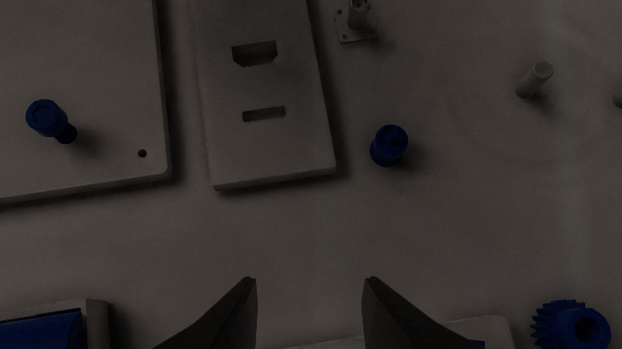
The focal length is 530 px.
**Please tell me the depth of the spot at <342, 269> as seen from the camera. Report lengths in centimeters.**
20.3 cm.

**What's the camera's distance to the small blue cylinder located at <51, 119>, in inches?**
7.4 in.

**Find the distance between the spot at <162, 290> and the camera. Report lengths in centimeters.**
20.0 cm.

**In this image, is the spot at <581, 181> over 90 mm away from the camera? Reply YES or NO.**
YES.

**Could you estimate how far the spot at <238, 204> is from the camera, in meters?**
0.210 m.

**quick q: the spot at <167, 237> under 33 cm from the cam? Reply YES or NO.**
YES.

